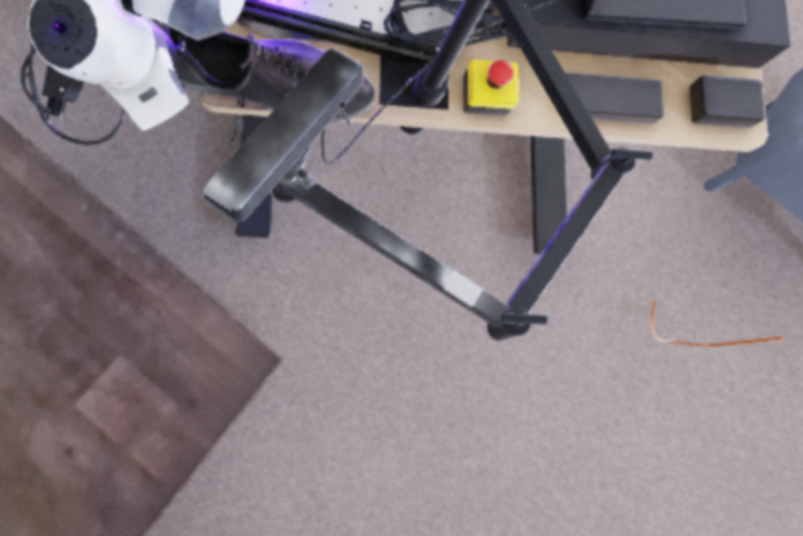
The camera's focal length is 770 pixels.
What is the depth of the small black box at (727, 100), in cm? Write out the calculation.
Real span ≈ 7.6 cm
Endpoints: (725, 125), (729, 77)
Apparent span = √((729 − 725)² + (125 − 77)²) = 48 px
Distance from the camera = focal length × real span / apparent span = 770 × 7.6 / 48 = 121.9 cm
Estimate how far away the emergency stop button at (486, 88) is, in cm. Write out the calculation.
Real span ≈ 8.3 cm
Endpoints: (463, 88), (518, 88)
Apparent span = 518 − 463 = 55 px
Distance from the camera = focal length × real span / apparent span = 770 × 8.3 / 55 = 116.2 cm
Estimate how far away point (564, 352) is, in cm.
193.5
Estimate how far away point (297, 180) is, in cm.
72.9
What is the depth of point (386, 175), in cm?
198.5
